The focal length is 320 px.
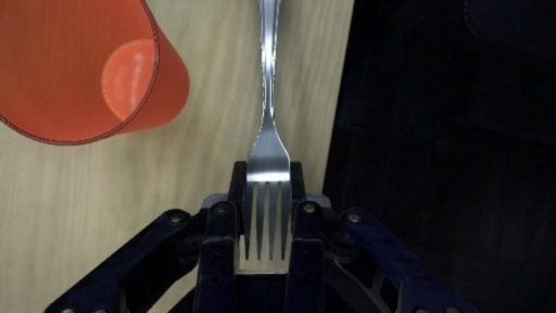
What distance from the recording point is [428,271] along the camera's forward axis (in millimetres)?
108

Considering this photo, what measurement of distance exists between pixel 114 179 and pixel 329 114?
14.8 centimetres

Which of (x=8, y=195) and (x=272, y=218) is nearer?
(x=272, y=218)

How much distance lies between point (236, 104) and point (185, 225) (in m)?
0.100

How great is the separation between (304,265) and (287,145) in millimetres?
112

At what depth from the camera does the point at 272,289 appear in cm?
10.5

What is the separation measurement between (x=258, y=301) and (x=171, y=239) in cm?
4.5

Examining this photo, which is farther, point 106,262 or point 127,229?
point 127,229

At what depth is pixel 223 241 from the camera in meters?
0.114

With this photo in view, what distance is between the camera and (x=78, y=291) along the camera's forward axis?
0.334 feet

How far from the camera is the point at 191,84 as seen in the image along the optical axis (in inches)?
8.05

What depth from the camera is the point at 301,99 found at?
206 millimetres

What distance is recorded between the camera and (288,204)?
16.4cm

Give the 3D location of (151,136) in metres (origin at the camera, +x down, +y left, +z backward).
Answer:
(-0.013, 0.083, -0.206)

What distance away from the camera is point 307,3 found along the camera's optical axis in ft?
0.665

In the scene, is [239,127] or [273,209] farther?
[239,127]

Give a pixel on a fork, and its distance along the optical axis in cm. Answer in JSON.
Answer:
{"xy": [263, 159], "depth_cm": 17.4}

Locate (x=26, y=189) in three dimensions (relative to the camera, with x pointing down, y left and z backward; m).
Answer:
(0.022, 0.165, -0.207)
